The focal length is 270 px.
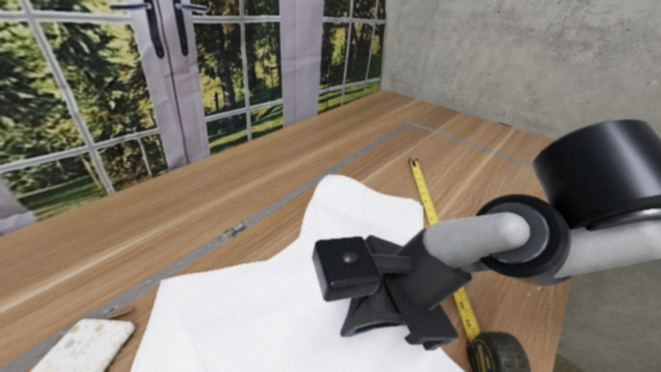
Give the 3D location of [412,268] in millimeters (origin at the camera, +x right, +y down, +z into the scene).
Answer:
(69, 69, 225)

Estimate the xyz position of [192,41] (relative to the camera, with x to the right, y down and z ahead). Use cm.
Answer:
(-26.5, -27.7, 51.2)

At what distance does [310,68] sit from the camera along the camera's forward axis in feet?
2.615

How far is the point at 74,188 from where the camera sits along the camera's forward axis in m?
0.492

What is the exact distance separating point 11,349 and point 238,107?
1.802ft

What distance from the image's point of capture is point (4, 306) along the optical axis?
0.354 metres

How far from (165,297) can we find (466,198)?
0.574 metres

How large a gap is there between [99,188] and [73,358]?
0.338 metres

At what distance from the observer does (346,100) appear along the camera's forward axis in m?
0.994

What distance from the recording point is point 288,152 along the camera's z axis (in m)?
0.696

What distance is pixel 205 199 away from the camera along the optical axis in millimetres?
537

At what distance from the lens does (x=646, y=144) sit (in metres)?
0.149

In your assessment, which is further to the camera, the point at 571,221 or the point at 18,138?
the point at 18,138

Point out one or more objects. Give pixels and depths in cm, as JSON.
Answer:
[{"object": "white patterned pen bag", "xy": [75, 351], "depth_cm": 30.1}]

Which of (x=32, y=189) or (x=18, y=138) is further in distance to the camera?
(x=32, y=189)

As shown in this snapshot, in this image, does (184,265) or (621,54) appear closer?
(184,265)

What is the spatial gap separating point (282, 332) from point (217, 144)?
0.510m

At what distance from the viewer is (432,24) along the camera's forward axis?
2.992 ft
